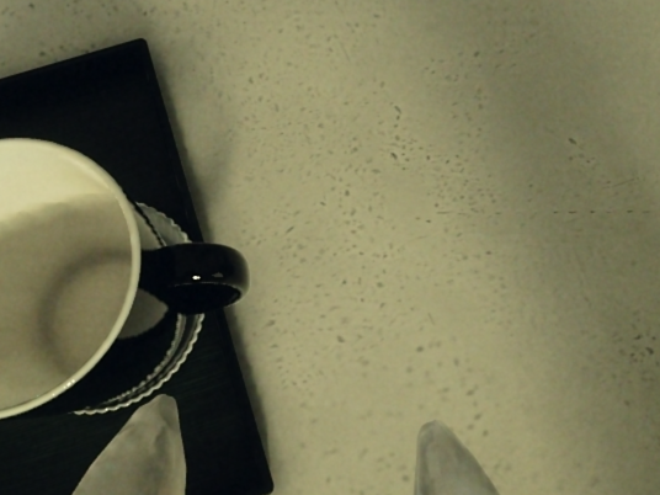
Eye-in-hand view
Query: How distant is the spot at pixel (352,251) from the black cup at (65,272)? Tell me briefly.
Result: The distance is about 0.140 m.
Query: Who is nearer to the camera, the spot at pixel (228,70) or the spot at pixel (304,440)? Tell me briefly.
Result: That would be the spot at pixel (304,440).
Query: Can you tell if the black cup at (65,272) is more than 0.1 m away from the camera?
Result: Yep
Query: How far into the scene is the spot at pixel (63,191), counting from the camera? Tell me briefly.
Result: Approximately 0.212 m.
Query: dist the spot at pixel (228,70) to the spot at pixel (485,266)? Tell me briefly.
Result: Around 0.179 m.
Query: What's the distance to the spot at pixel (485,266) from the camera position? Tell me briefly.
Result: 0.272 m or so.
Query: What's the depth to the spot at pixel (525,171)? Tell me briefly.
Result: I'd estimate 0.287 m.
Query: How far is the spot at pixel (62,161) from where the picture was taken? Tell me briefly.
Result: I'd estimate 0.186 m.
